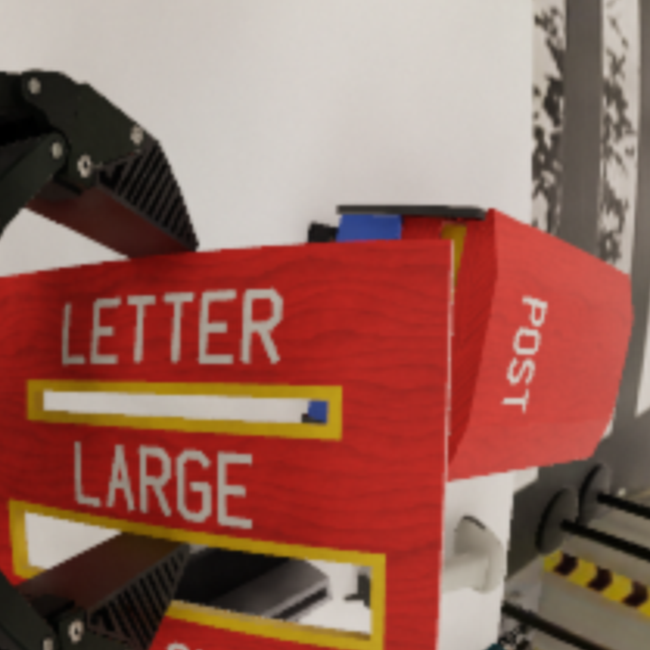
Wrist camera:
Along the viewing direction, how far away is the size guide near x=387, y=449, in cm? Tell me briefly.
About 15.8 cm.
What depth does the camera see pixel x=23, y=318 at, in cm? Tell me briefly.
Maybe 21.3 cm.
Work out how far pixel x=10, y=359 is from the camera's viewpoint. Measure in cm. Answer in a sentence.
It's 21.3 cm away.
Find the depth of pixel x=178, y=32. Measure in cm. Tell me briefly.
33.5 cm.
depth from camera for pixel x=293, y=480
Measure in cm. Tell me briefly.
Maybe 16.6 cm.
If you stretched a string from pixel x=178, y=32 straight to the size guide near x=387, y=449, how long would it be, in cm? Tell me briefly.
approx 30.6 cm
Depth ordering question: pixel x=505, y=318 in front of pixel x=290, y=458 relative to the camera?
no
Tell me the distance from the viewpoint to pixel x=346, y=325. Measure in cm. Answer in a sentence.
Pixel x=346, y=325 sits about 16.6 cm away.
